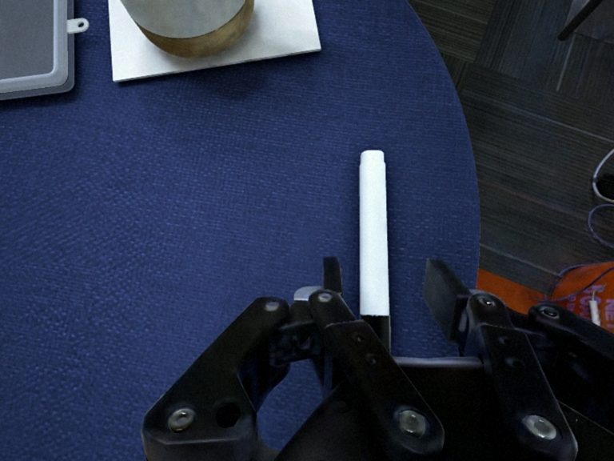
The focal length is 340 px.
[INFO] depth of the white marker at (368, 289): 205mm
[INFO] the spot at (412, 6) distance to camera: 1111mm
[INFO] additional distance the spot at (486, 282) beyond the spot at (97, 430): 727mm
[INFO] depth of the spot at (612, 56): 1059mm
[INFO] closer to camera (the spot at (407, 440) vs the spot at (281, 84)): the spot at (407, 440)
